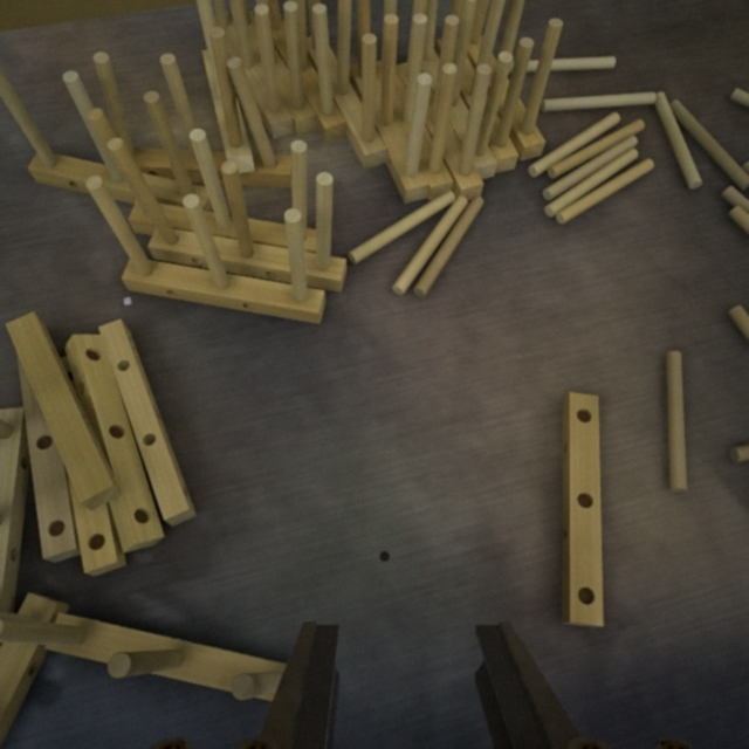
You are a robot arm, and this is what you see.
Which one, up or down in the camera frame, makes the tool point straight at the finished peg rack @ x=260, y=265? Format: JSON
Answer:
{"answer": "up"}
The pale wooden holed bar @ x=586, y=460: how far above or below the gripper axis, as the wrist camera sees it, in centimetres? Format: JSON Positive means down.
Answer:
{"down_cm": -2.7}
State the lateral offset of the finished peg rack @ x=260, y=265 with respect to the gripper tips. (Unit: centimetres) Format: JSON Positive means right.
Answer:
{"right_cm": -8.8}
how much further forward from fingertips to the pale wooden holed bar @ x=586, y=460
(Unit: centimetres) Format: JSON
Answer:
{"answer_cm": 16.9}
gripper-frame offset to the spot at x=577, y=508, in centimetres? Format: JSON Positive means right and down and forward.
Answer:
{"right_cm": 10.7, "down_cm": -0.2, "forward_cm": 15.5}
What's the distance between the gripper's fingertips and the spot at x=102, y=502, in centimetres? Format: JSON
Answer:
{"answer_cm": 21.0}
